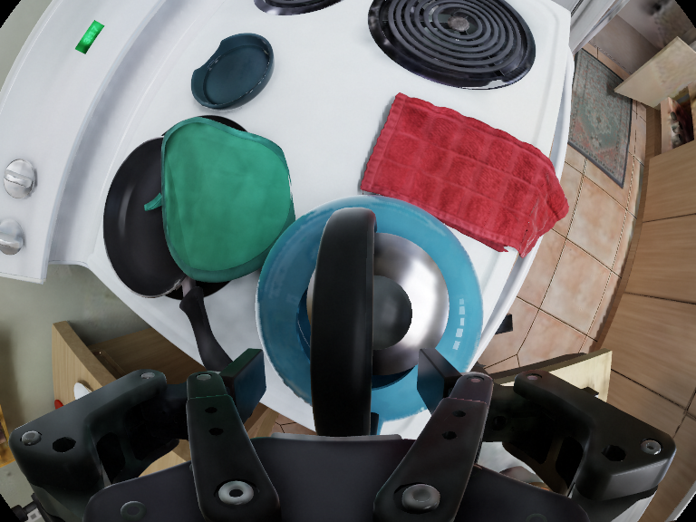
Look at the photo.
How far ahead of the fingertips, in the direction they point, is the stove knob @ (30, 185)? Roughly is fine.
6 centimeters
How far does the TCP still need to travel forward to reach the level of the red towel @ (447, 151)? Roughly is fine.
16 centimeters
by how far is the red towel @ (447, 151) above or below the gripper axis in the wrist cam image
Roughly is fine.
17 centimeters up
